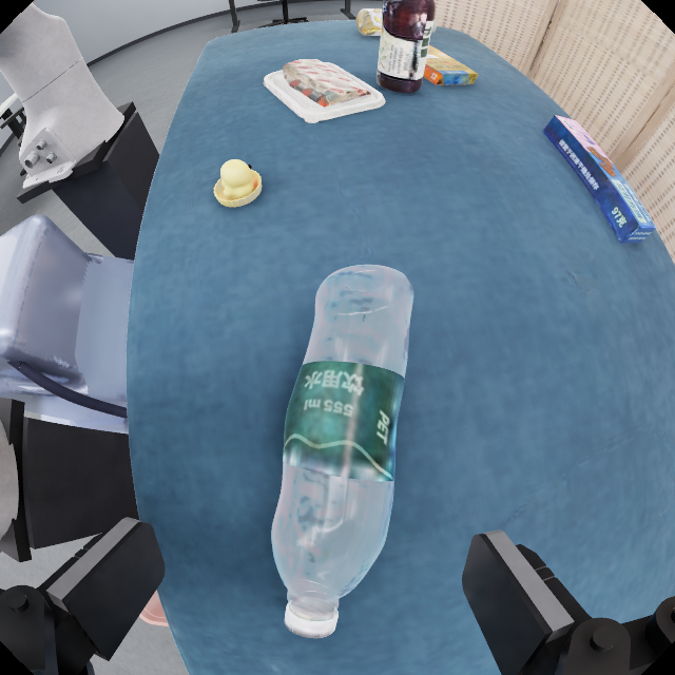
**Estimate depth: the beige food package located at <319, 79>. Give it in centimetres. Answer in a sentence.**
The beige food package located at <319, 79> has a depth from the camera of 31.4 centimeters.

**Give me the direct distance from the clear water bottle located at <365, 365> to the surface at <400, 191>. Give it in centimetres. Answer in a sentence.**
Between the clear water bottle located at <365, 365> and the surface at <400, 191>, the distance is 19.9 centimeters.

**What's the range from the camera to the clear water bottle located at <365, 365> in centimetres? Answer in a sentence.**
From the viewpoint of this photo, the clear water bottle located at <365, 365> is 15.4 centimeters away.

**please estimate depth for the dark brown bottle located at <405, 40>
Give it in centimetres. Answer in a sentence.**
Measured from the camera, the dark brown bottle located at <405, 40> is 26.1 centimeters away.

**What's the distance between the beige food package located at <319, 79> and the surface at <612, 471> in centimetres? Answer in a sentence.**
Between the beige food package located at <319, 79> and the surface at <612, 471>, the distance is 54.8 centimeters.

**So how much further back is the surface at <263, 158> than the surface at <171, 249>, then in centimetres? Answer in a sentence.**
The depth offset of the surface at <263, 158> relative to the surface at <171, 249> is 3.8 centimeters.

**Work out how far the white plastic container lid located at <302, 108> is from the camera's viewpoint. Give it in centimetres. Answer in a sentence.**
In camera coordinates, the white plastic container lid located at <302, 108> has a depth of 31.4 centimeters.

